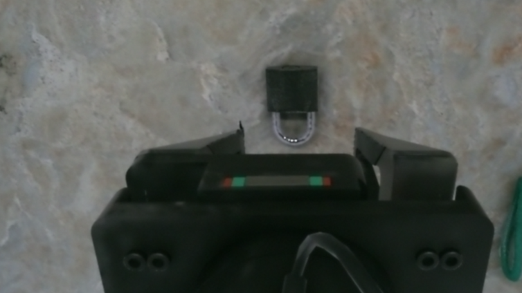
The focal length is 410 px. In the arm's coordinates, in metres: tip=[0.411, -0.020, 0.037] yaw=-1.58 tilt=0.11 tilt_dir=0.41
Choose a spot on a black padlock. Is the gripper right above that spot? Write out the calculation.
Black padlock: at (280, 81)
Going straight down, the gripper lands at: (303, 111)
Gap right in the picture ~ -0.013 m
Gap up in the picture ~ 0.019 m
Picture right, in the arm's axes = (cos(yaw), sin(yaw)) = (cos(-1.58), sin(-1.58)) = (-0.009, -1.000)
Picture up, in the arm's axes = (-sin(yaw), cos(yaw)) = (1.000, -0.009)
Move = gap right * picture right + gap up * picture up = -0.013 * (-0.009, -1.000) + 0.019 * (1.000, -0.009) = (0.019, 0.013) m
Goal = tip + move = (0.411, -0.020) + (0.019, 0.013) = (0.430, -0.007) m
Length of the move = sqrt(0.019**2 + 0.013**2) = 0.023 m
Lined up (within 0.02 m)? 0.023 >= 0.02, so no
